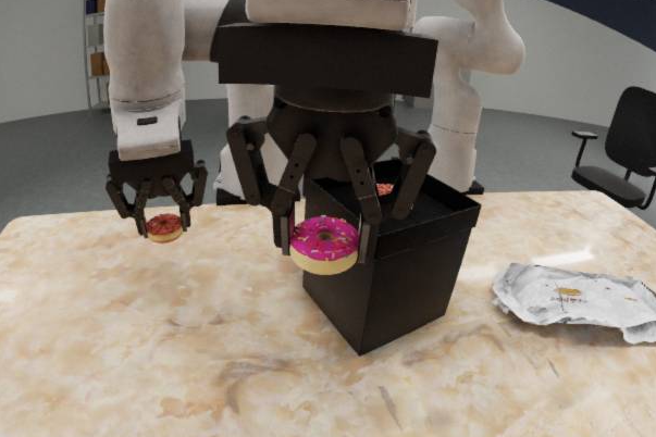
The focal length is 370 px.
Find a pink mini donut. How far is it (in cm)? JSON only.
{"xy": [325, 251], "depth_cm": 26.2}
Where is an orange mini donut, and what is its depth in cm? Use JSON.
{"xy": [164, 223], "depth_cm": 48.8}
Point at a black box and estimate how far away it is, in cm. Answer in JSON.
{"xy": [371, 317], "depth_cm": 39.3}
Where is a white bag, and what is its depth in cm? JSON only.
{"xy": [533, 295], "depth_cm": 50.6}
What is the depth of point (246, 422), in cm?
32.9
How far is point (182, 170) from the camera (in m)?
0.361
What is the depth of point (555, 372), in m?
0.404
